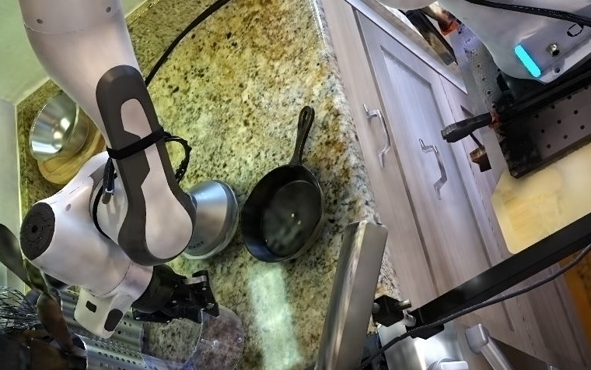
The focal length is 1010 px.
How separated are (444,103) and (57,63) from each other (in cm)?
110.4

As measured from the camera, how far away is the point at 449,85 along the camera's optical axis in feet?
7.021

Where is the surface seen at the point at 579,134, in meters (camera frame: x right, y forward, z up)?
(0.373, 1.323, 0.066)

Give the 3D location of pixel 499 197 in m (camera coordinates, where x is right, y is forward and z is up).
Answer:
(0.280, 1.386, -0.017)

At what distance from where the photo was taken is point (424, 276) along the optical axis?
5.123 feet

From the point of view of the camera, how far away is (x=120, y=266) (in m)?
1.286

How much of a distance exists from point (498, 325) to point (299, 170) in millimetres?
442

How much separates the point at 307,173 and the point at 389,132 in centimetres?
26.4

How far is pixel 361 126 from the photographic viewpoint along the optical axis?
5.432ft

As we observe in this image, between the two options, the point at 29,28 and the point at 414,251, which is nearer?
the point at 29,28

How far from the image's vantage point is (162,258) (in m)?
1.206

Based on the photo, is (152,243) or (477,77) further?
(477,77)

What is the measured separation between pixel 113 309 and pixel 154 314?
0.149 meters

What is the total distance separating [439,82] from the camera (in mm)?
2100

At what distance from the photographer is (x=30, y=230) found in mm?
1227

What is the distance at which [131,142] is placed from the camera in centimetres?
113.4

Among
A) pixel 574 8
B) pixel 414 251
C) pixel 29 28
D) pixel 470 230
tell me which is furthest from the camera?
pixel 470 230
